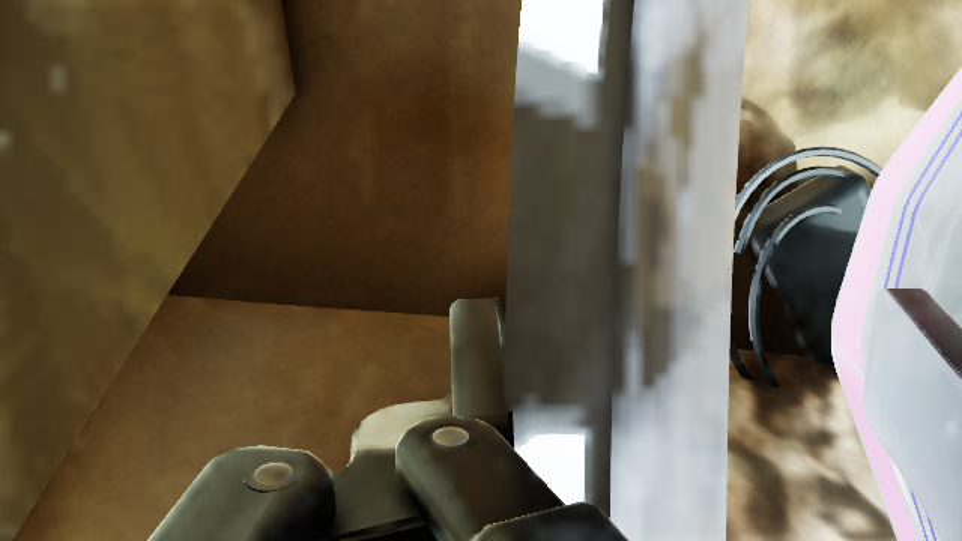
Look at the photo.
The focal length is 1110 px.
Compared with the fingertips, pixel column 771, row 540 sits off to the side by 5 centimeters right.
The distance separating pixel column 483, row 96 from the fingertips is 21 centimeters.
The move that takes the tool tip to pixel column 86, row 68, in its own frame, is 11 centimeters left, 3 centimeters up and 7 centimeters forward.
